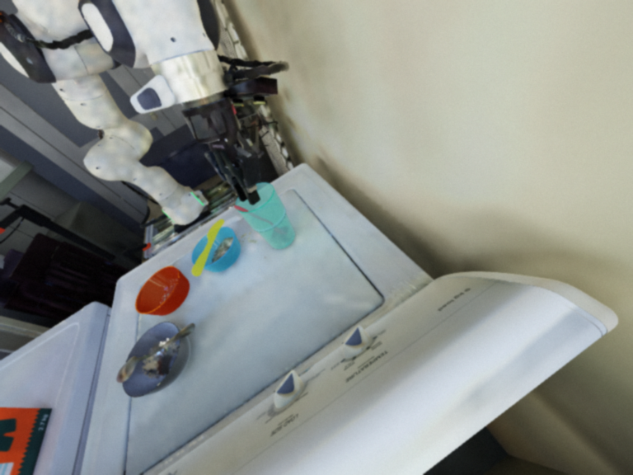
Depth reading at the orange bowl located at [168, 292]?
(A) 0.583 meters (B) 1.261 meters
(A) 0.583 meters

What is the depth separation between the small washer knob located at [355, 339] and the silver spoon located at [128, 367], the farther of the two?
(A) 0.210 meters (B) 0.074 meters (C) 0.125 meters (D) 0.353 meters
(C) 0.125 meters

Measure the straight-line distance from pixel [45, 312] to the silver spoon located at [128, 367].
(A) 5.176 meters (B) 2.182 meters (C) 3.361 meters (D) 1.417 meters
(D) 1.417 meters

Is pixel [3, 266] or the blue bowl located at [233, 257] the nearer one?
(A) pixel [3, 266] (B) the blue bowl located at [233, 257]
(B) the blue bowl located at [233, 257]

Need depth of pixel [3, 14] from the camera.
(A) 0.434 meters (B) 0.741 meters (C) 0.149 meters (D) 0.255 meters
(A) 0.434 meters

